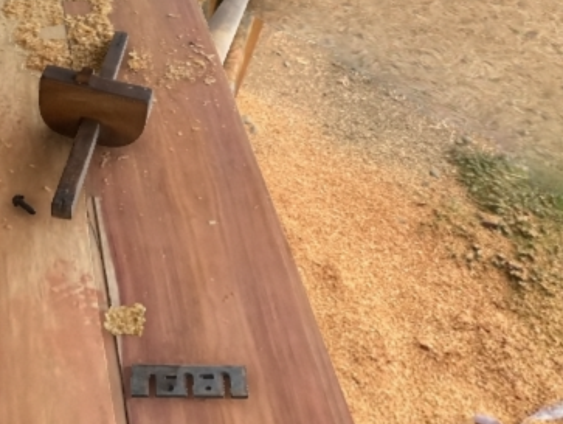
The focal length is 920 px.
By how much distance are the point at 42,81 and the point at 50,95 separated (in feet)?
0.05

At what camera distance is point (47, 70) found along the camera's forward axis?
80.4cm

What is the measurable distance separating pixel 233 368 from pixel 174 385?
4.5 centimetres

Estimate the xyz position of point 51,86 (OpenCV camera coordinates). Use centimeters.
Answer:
(-20.2, -11.0, 79.7)

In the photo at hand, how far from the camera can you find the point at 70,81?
0.80 metres

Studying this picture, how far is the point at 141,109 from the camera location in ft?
2.63

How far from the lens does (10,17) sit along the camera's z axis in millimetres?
963

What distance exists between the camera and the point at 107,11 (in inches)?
39.31

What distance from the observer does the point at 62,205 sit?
724 mm

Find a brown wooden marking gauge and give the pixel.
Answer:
(106, 103)

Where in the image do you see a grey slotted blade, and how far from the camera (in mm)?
(210, 389), 656 mm

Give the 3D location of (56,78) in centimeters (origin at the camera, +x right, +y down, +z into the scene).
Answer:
(-19.9, -11.7, 79.9)

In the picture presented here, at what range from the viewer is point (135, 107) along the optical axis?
802 millimetres

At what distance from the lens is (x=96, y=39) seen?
95.4 cm
